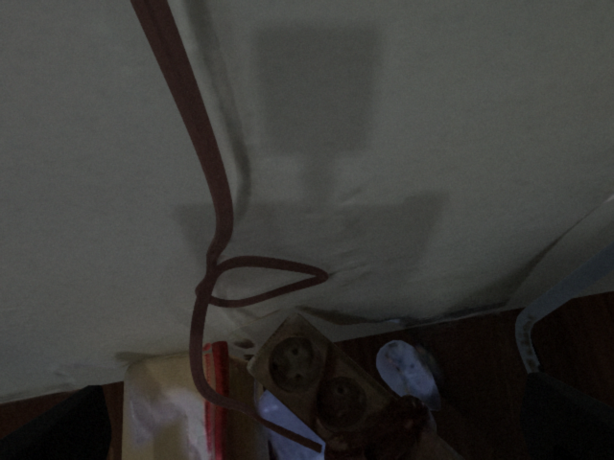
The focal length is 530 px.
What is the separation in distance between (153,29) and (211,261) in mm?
182

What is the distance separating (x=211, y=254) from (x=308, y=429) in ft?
0.976

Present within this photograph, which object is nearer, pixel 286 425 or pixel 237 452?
pixel 237 452

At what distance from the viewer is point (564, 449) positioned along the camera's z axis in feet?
0.330

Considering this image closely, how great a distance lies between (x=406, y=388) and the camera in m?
0.493

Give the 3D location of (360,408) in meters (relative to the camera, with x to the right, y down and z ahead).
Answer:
(0.043, 0.146, 0.430)

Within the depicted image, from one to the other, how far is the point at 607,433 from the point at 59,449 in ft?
0.298

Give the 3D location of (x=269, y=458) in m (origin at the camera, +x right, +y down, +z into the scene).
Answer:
(-0.038, 0.227, 0.522)

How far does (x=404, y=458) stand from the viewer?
423mm

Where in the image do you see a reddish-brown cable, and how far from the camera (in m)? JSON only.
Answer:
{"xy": [165, 25], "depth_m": 0.114}

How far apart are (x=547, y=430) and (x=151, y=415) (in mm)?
470

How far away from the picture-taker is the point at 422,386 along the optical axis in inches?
19.39

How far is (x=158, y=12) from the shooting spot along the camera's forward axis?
0.111 m

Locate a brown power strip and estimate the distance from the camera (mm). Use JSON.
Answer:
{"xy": [334, 413], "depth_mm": 429}

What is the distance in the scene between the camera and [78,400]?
0.100m

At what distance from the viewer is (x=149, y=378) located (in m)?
0.521

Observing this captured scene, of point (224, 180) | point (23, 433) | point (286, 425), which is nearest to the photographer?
point (23, 433)

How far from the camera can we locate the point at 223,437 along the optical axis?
0.471m

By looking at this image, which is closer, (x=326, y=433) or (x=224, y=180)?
(x=224, y=180)
